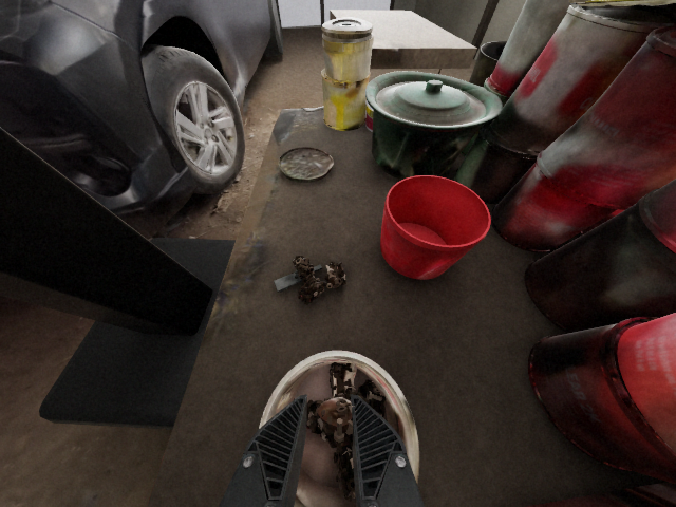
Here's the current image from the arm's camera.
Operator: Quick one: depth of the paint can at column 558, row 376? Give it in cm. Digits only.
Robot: 18.4
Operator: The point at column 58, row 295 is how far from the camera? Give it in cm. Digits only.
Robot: 33.1
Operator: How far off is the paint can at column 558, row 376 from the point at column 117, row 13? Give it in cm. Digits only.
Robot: 127.8
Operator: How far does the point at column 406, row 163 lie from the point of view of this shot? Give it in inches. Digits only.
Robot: 13.8
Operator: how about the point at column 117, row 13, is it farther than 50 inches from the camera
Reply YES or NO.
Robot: NO
